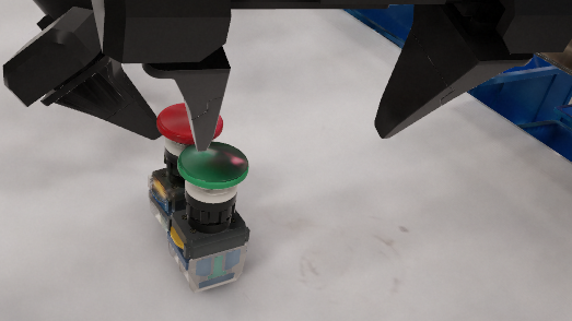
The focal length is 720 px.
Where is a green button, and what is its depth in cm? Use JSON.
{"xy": [211, 186], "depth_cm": 37.5}
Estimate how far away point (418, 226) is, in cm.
49.0
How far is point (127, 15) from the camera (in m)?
0.216
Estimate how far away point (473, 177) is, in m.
0.545
